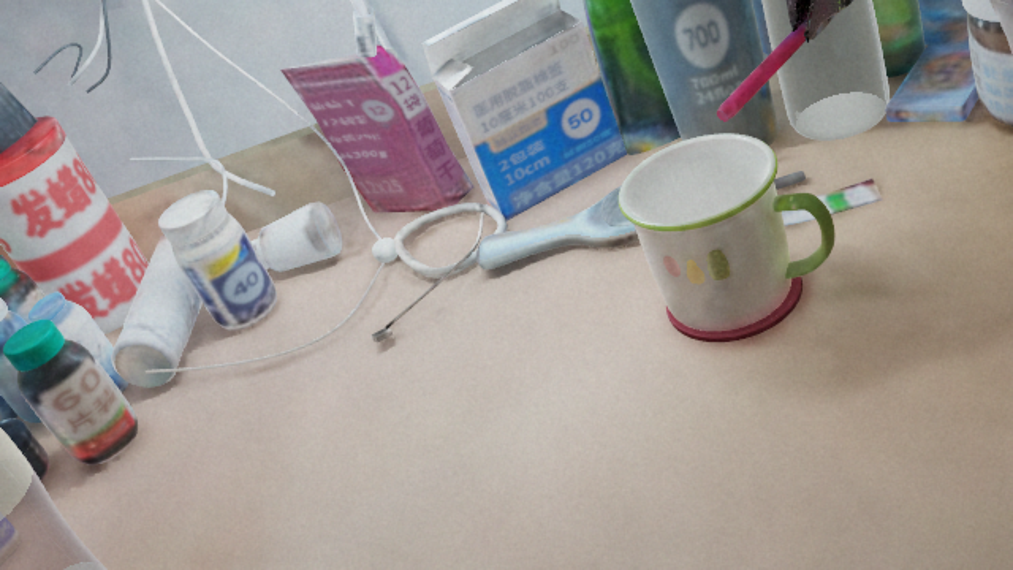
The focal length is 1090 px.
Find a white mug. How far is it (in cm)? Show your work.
Pixel: (679, 211)
Edges: (688, 139), (773, 310)
Apparent size = sqrt((773 - 688)**2 + (310 - 139)**2) = 191 px
Physical size ~ 12.2 cm
Distance = focal length * physical size / apparent size = 1090 * 12.2 / 191 = 69.6 cm
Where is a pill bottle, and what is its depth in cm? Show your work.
Pixel: (59, 401)
Edges: (47, 361), (117, 454)
Apparent size = sqrt((117 - 47)**2 + (454 - 361)**2) = 116 px
Physical size ~ 9.0 cm
Distance = focal length * physical size / apparent size = 1090 * 9.0 / 116 = 84.6 cm
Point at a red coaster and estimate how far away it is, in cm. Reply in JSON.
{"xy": [763, 323], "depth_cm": 68.0}
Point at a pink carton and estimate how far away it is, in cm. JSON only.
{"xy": [398, 149], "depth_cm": 91.3}
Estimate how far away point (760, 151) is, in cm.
66.9
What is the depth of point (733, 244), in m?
0.643
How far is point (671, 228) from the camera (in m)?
0.635
